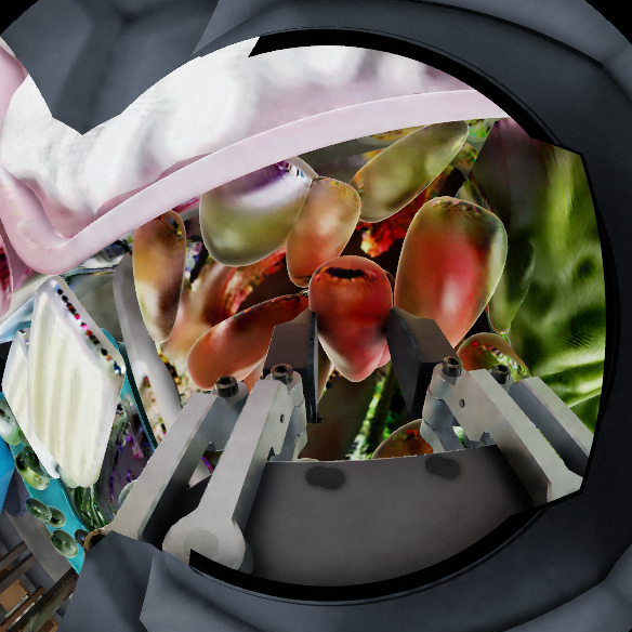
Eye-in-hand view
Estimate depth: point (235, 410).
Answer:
approx. 6.3 cm
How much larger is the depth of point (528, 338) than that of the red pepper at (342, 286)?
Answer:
approx. 3.6 cm
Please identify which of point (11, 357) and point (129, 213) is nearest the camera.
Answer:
point (129, 213)
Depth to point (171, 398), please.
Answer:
approx. 21.4 cm
